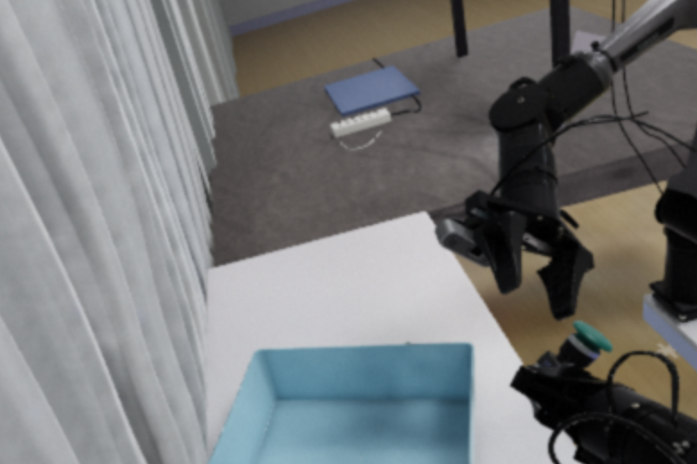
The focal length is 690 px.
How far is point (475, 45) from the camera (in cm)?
227.4
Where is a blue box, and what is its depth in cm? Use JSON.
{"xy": [348, 434], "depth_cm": 95.9}
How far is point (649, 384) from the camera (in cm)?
184.3
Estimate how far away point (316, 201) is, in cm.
162.7
